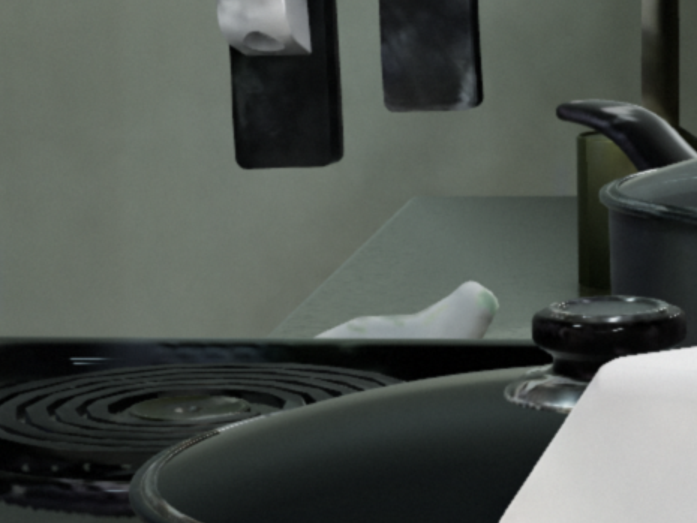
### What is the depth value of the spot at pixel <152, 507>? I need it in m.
about 1.05 meters

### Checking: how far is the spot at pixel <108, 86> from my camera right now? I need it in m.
about 2.55 meters

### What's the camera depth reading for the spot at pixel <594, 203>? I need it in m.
about 2.13 meters

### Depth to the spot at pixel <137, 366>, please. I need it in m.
about 1.68 meters

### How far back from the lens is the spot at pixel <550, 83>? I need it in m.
about 2.50 meters

